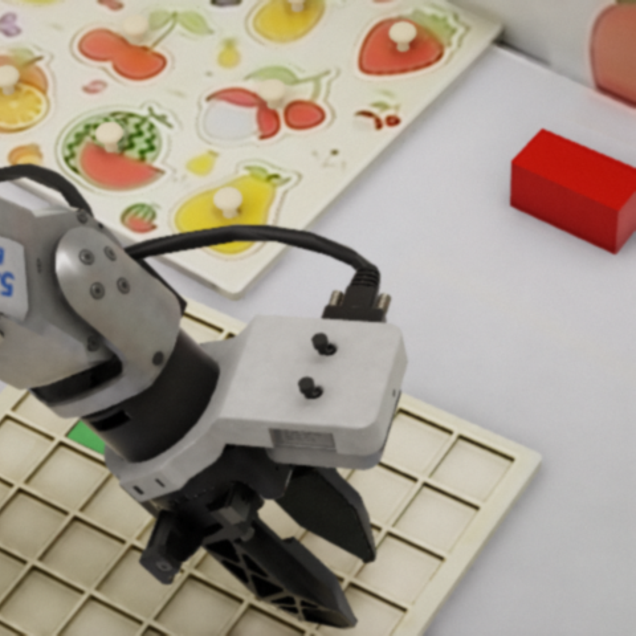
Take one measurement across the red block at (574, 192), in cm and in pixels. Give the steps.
Physical size ≈ 3.9 cm
Endpoints: (558, 229), (594, 150)
Size in pixels = √((594 − 558)² + (229 − 150)²) = 87 px
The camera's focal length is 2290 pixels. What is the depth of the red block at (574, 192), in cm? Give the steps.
Depth = focal length × physical size / size in pixels = 2290 × 3.9 / 87 = 102.7 cm
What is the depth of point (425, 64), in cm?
111.4
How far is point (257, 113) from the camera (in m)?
1.101
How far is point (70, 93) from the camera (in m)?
1.121
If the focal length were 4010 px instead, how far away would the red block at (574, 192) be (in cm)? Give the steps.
Depth = focal length × physical size / size in pixels = 4010 × 3.9 / 87 = 179.8 cm
